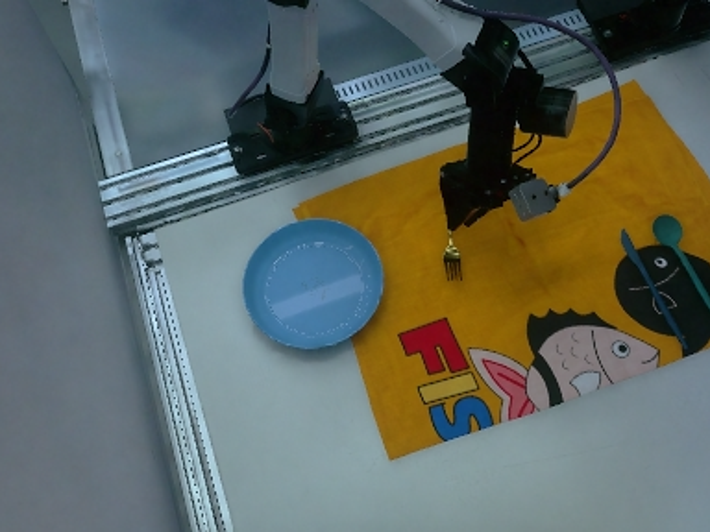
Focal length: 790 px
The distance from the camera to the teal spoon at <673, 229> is 45 inches.
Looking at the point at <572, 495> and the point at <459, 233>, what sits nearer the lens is the point at <572, 495>.
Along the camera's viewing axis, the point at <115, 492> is 32 inches out.
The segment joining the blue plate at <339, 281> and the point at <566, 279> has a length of 12 inches.
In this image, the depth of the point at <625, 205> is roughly 46 inches.
